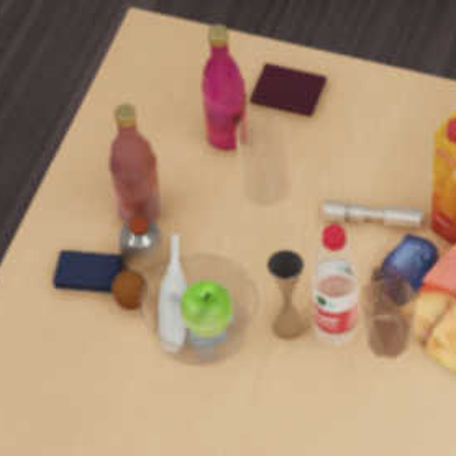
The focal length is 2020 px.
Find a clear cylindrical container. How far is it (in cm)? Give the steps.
Location: (255, 138)
Opposite edges: (261, 111), (266, 206)
Apparent size = √((266 − 261)² + (206 − 111)²) = 95 px
Physical size ≈ 14.3 cm
Distance from the camera = focal length × physical size ÷ apparent size = 2020 × 14.3 ÷ 95 = 304.1 cm
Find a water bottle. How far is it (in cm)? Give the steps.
Location: (343, 294)
Opposite edges: (311, 285), (359, 285)
Apparent size = 359 − 311 = 48 px
Physical size ≈ 6.5 cm
Distance from the camera = focal length × physical size ÷ apparent size = 2020 × 6.5 ÷ 48 = 273.5 cm
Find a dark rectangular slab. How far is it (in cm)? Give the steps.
Location: (273, 77)
Opposite edges: (257, 82), (319, 97)
Apparent size = √((319 − 257)² + (97 − 82)²) = 64 px
Physical size ≈ 9.9 cm
Distance from the camera = focal length × physical size ÷ apparent size = 2020 × 9.9 ÷ 64 = 312.5 cm
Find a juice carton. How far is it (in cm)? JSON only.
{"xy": [451, 155], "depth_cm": 280.8}
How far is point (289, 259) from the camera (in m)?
2.77
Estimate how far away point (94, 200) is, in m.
2.98
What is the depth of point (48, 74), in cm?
405.3
